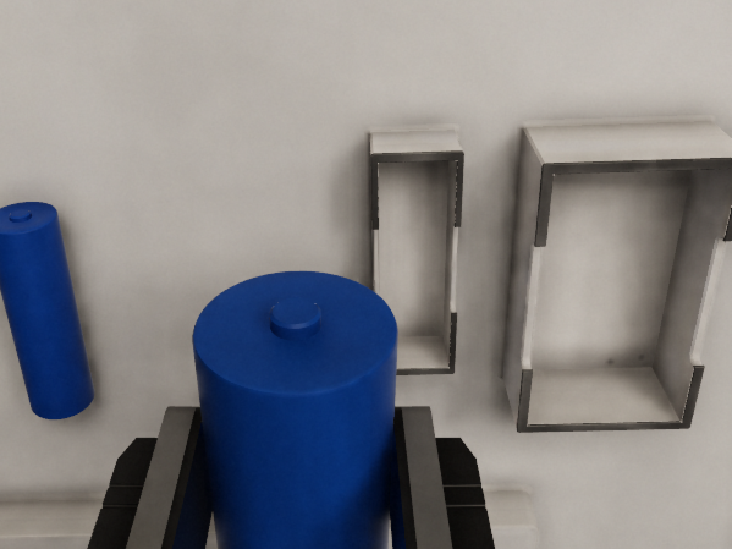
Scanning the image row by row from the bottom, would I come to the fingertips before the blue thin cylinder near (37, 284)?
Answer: yes
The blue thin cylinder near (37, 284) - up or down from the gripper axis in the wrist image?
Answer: up
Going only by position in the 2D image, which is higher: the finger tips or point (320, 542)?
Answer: the finger tips
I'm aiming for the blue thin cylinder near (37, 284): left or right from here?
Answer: left
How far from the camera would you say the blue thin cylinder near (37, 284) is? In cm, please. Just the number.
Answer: 16.8
